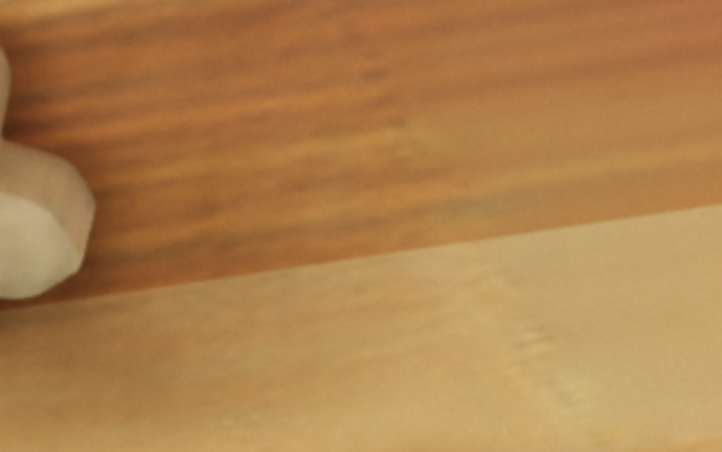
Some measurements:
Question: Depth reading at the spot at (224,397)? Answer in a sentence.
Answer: That's 13.4 centimeters.

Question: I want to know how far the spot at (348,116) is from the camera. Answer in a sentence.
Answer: I'd estimate 12.9 centimeters.

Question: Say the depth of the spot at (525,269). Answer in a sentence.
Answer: It's 13.6 centimeters away.

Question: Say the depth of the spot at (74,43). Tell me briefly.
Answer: Close to 12.2 centimeters.

